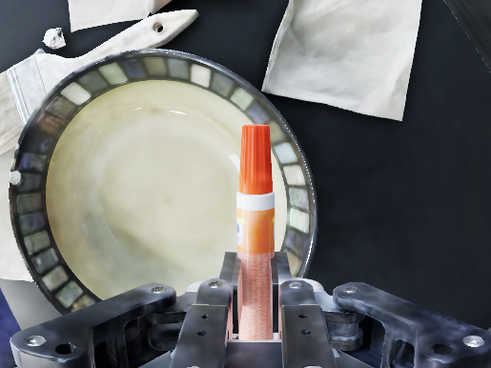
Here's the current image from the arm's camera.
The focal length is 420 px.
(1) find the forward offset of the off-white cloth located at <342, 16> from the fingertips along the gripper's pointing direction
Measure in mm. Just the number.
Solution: 117
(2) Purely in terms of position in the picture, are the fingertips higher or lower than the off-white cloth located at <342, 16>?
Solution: lower
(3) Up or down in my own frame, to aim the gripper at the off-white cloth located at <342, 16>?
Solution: up
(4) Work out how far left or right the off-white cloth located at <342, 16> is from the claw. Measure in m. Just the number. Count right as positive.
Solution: +0.062
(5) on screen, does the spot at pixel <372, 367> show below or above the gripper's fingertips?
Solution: below
